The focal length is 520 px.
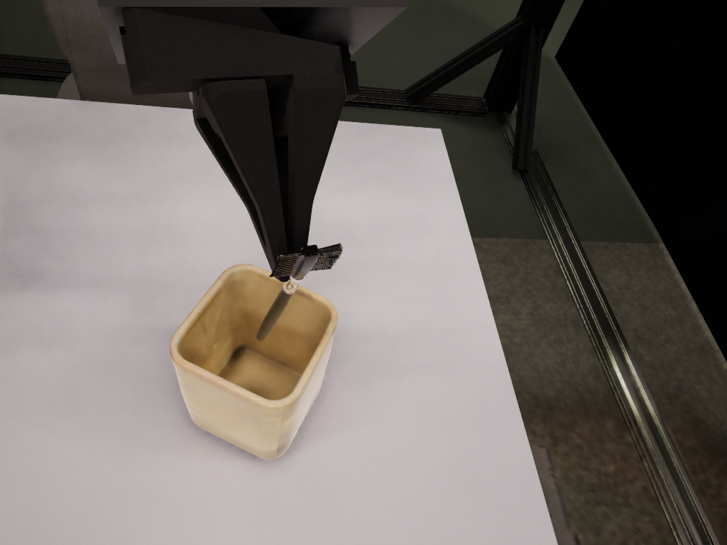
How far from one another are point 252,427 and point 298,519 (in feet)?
0.274

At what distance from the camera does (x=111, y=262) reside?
1.454ft

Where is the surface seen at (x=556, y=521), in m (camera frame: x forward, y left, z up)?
(1.052, -0.389, -0.503)

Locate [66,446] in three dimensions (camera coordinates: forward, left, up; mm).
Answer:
(353, 201, -118)

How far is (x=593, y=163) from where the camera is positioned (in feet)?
5.808

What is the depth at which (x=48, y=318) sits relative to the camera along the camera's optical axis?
40.5cm

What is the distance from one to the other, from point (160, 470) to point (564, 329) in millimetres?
1182

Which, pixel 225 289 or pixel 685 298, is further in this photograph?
pixel 685 298

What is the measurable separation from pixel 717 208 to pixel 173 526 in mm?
1542

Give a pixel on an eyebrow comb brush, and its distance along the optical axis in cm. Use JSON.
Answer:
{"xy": [305, 261], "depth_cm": 18.1}

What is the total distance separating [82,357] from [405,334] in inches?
9.98

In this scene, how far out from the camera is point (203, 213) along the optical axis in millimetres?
490

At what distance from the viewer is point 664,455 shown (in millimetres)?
1154

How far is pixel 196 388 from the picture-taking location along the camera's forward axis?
0.304 metres

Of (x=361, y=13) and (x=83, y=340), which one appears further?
(x=83, y=340)

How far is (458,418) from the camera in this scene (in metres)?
0.413

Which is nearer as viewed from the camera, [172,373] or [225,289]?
[225,289]

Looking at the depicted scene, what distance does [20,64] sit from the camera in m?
1.549
